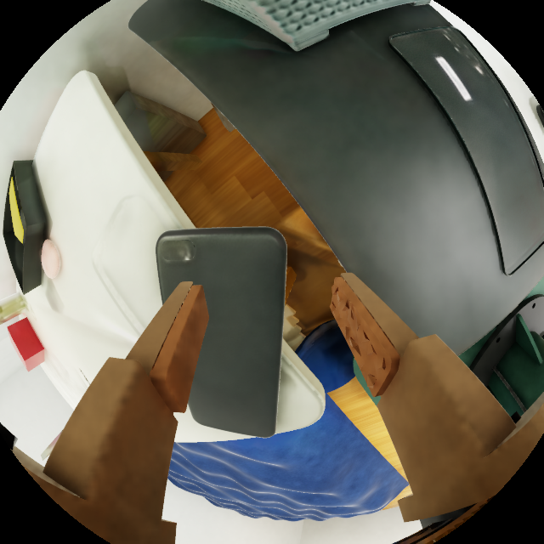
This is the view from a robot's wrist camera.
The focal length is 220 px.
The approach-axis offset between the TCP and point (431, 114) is 4.5 cm.
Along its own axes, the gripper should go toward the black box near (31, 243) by 28.2 cm to the left and 0.6 cm up.
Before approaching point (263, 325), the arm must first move 0.1 cm to the left and 4.1 cm down.
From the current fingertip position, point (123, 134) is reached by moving 10.0 cm to the left, 7.9 cm up and 9.2 cm forward.
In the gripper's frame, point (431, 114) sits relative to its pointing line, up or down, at 8.4 cm up.
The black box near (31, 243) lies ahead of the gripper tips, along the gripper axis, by 10.9 cm.
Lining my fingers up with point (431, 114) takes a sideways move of 9.5 cm to the right.
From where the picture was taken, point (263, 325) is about 11.7 cm away.
